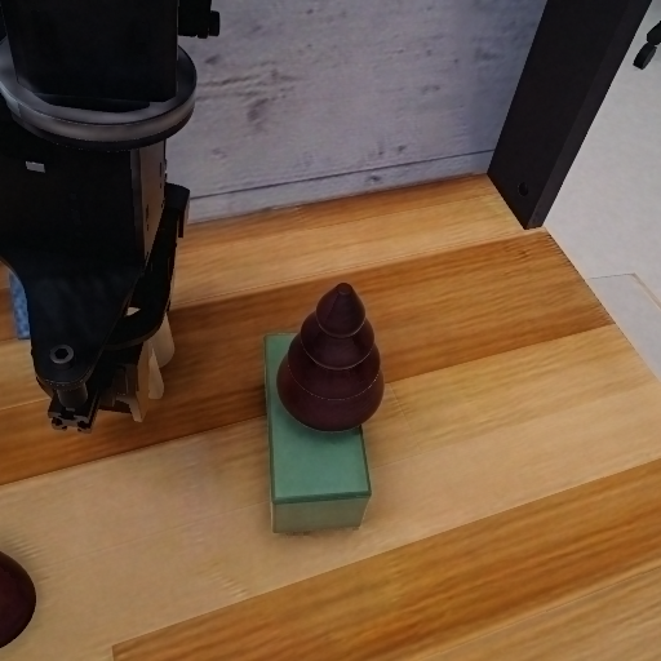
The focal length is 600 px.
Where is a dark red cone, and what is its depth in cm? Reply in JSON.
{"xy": [340, 346], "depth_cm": 16.0}
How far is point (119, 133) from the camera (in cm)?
11.7
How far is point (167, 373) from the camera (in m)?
0.229
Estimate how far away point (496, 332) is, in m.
0.253
